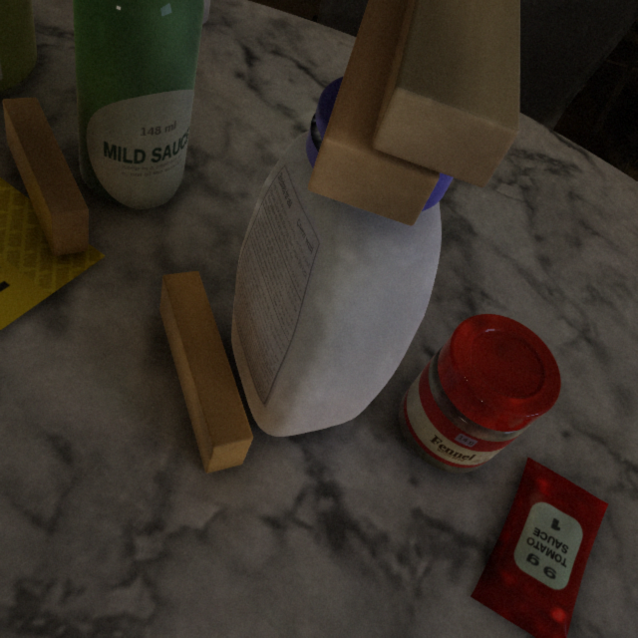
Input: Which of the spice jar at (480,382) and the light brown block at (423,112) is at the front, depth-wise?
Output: light brown block
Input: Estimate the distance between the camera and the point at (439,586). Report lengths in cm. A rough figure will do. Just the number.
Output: 23
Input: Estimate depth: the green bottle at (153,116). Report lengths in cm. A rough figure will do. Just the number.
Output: 25
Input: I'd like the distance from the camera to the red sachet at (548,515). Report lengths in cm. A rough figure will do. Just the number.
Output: 25
